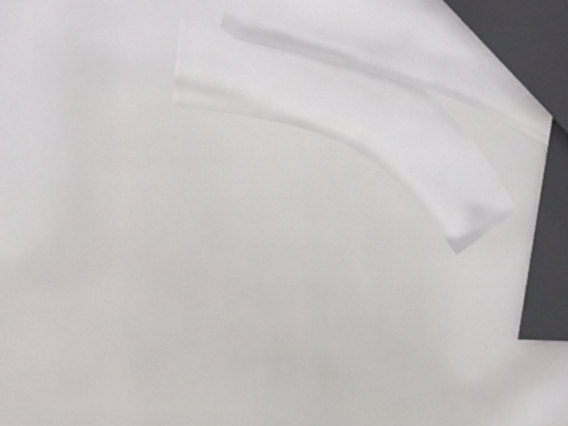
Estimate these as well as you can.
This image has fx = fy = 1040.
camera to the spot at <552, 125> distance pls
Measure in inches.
13.3 inches.

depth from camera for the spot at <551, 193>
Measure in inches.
13.3 inches.

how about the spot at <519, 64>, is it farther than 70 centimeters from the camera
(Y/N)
N.

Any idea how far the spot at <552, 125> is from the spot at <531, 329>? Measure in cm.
6.7 centimeters.

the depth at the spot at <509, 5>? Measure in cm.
32.8 centimeters.

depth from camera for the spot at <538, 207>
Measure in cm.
33.9 centimeters.

